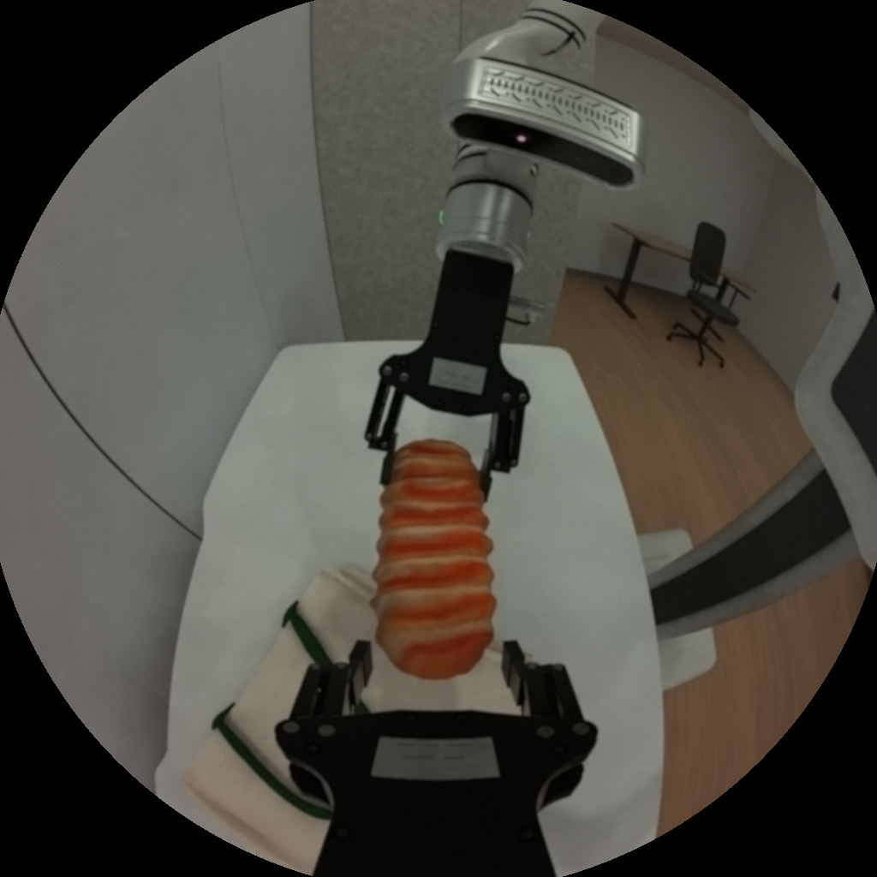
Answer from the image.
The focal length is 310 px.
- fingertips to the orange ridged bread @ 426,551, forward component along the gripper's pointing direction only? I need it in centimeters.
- 3 centimeters
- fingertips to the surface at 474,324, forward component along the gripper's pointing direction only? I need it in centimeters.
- 3 centimeters
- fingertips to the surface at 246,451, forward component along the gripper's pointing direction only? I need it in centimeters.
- 29 centimeters
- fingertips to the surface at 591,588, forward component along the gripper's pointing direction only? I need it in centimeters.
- 19 centimeters
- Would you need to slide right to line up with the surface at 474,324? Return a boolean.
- true
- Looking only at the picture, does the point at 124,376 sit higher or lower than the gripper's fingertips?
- higher
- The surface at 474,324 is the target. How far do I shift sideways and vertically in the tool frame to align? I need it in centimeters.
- right: 2 centimeters, then up: 17 centimeters
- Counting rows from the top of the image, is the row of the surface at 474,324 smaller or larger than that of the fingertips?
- smaller
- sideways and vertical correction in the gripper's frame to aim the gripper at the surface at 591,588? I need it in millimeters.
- right: 174 millimeters, then down: 46 millimeters
